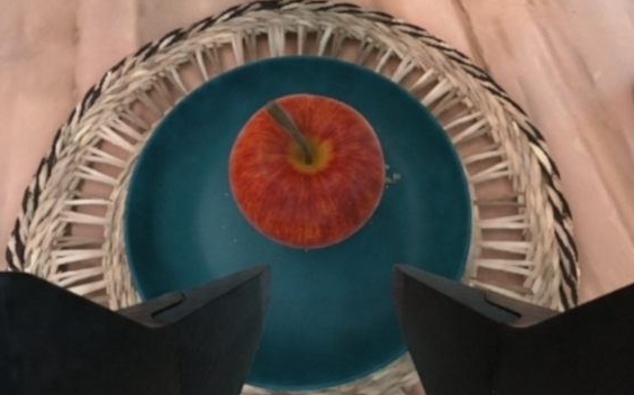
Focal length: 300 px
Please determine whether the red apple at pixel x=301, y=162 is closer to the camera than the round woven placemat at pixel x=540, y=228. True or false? true
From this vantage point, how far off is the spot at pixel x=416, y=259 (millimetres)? 190 millimetres
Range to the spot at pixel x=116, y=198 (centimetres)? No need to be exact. 21 centimetres
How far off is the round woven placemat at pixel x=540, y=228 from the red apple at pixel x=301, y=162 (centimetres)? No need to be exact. 18 centimetres
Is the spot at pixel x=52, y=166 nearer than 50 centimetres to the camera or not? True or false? true
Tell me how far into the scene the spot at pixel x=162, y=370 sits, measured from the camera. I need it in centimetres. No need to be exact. 4 centimetres
